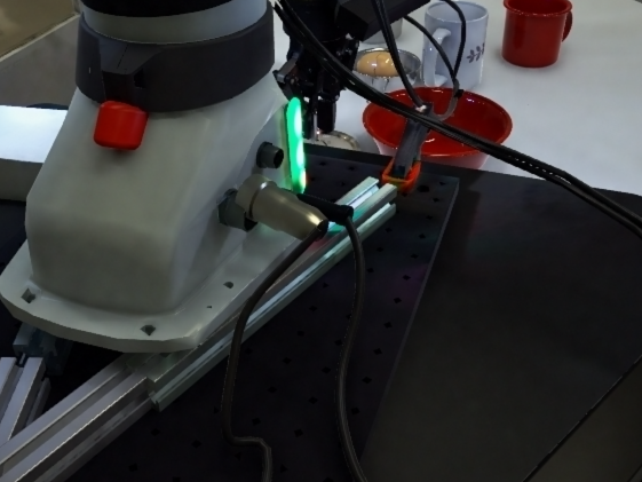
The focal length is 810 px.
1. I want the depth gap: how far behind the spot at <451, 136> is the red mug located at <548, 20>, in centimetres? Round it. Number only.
54
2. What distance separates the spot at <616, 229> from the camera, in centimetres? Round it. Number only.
63
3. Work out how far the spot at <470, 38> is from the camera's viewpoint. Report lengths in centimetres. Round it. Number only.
104
